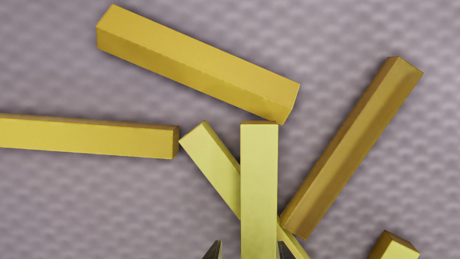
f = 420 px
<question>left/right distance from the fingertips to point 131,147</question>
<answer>59 millimeters left</answer>
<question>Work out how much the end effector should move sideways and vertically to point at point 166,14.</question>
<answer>42 millimeters left, 90 millimeters up</answer>
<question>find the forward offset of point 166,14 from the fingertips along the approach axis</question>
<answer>70 millimeters</answer>
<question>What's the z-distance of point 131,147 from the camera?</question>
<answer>207 millimeters</answer>
